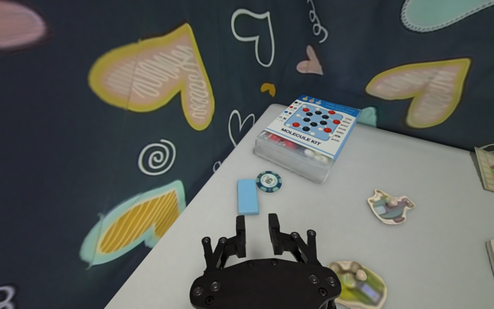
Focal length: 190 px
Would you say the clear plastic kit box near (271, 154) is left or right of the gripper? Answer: The answer is right.
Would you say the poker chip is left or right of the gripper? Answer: The answer is right.
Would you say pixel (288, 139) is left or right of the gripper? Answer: The answer is right.
